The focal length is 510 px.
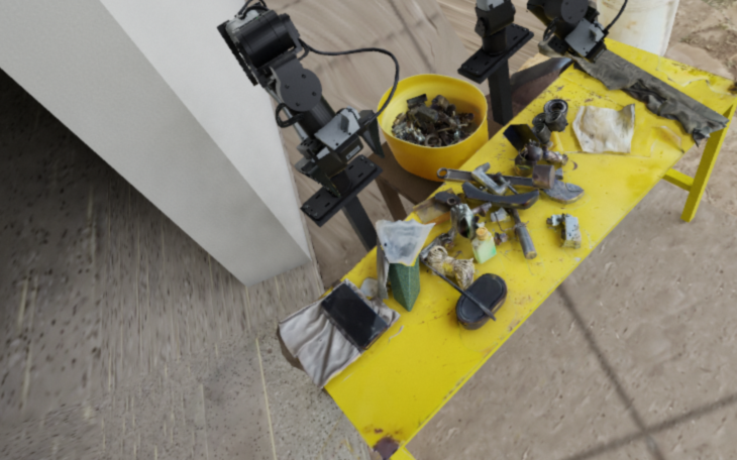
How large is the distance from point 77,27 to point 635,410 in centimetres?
153.1

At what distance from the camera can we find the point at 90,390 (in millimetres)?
1786

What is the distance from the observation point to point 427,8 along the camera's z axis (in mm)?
2429

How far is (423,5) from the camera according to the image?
2451 millimetres

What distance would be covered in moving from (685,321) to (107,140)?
1.544m

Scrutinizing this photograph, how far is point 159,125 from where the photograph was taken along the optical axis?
1.244 metres

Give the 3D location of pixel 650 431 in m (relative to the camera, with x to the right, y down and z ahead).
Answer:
(0.701, 0.501, 1.232)

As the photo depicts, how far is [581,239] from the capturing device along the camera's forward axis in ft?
3.192

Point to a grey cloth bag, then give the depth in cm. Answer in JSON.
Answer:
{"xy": [313, 328], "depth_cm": 107.0}

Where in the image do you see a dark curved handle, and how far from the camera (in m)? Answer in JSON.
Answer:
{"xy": [525, 199], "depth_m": 1.042}

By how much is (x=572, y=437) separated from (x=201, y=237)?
1.188 metres

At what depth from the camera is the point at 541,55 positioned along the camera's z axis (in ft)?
6.426

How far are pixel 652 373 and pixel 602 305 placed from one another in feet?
0.729

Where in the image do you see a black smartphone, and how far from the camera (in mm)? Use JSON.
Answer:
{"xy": [349, 310], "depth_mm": 1049}

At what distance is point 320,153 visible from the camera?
1.114 m

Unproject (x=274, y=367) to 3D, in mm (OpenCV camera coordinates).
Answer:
(-299, 440, 1630)

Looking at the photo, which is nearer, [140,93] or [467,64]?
[140,93]

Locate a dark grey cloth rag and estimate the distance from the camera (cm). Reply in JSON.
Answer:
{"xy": [679, 110], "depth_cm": 108.3}

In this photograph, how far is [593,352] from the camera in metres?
1.373

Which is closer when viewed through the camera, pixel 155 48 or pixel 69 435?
pixel 155 48

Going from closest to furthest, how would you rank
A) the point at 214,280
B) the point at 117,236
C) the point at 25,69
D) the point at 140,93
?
the point at 25,69 → the point at 140,93 → the point at 214,280 → the point at 117,236

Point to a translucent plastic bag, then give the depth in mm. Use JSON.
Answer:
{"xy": [405, 235], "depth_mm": 1016}
